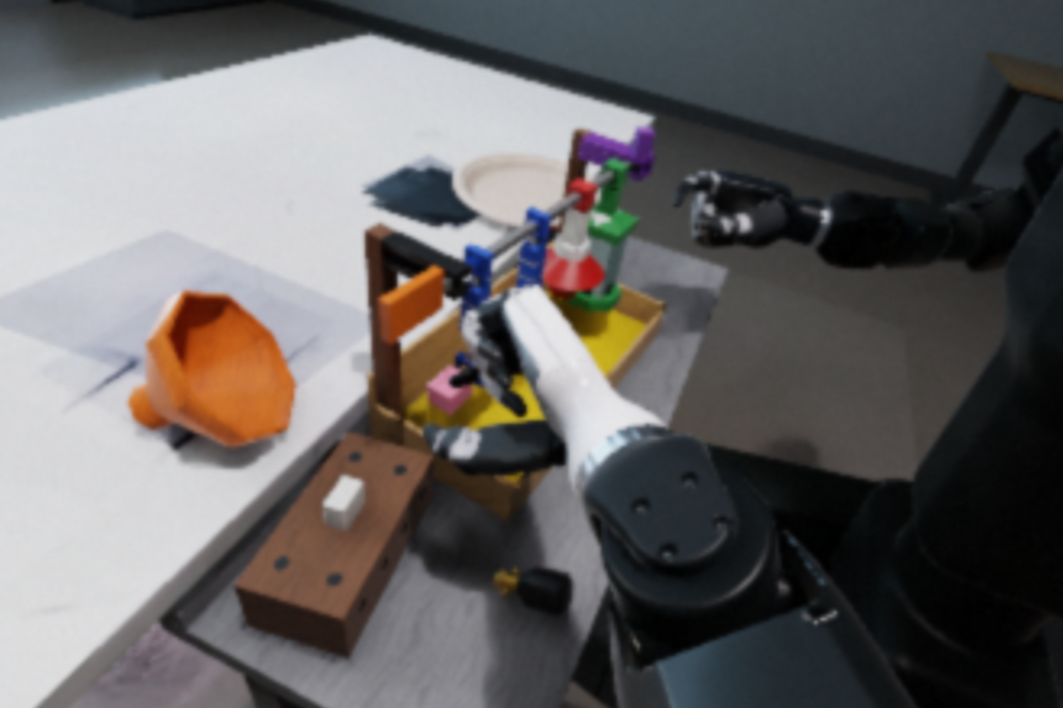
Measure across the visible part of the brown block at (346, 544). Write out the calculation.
Actual span ≈ 8.2 cm
Opposite edges: (287, 513), (394, 569)
Span in the image = sqrt((394 - 287)^2 + (569 - 513)^2) = 121 px
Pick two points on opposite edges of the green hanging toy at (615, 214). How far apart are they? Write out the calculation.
Actual span ≈ 7.9 cm
Opposite edges: (608, 242), (629, 164)
Span in the image = sqrt((629 - 608)^2 + (242 - 164)^2) = 81 px
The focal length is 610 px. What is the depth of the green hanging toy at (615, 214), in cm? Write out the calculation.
Depth = focal length * actual span / span in the image = 610 * 7.9 / 81 = 59.5 cm
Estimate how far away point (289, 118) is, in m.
0.929
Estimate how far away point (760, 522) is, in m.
0.217
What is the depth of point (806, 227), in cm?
66.5
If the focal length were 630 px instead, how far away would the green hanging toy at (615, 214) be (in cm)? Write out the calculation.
Depth = focal length * actual span / span in the image = 630 * 7.9 / 81 = 61.4 cm
